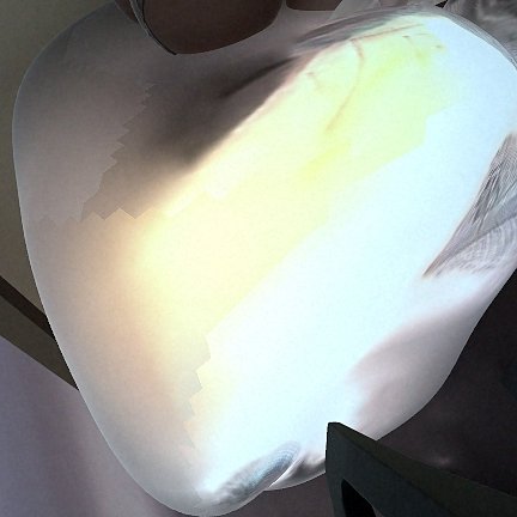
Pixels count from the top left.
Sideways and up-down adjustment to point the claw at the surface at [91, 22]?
That's 99mm to the left and 189mm up.
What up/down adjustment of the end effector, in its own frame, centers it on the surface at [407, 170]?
Move 61mm up.
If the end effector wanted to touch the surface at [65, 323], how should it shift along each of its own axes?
The hand-frame displacement from the fingertips to the surface at [65, 323] is 84mm to the left, 43mm down and 191mm forward.
